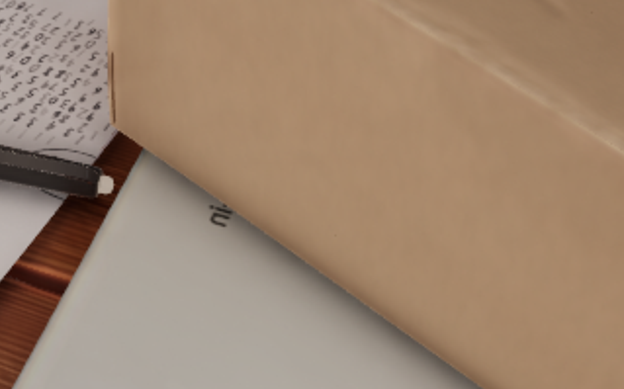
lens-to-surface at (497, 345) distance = 405 mm
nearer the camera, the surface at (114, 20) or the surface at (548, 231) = The surface at (548, 231)
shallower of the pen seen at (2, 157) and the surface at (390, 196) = The surface at (390, 196)
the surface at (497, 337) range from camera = 403 mm
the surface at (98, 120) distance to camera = 504 mm
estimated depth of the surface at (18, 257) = 459 mm
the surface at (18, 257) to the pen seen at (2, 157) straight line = 35 mm
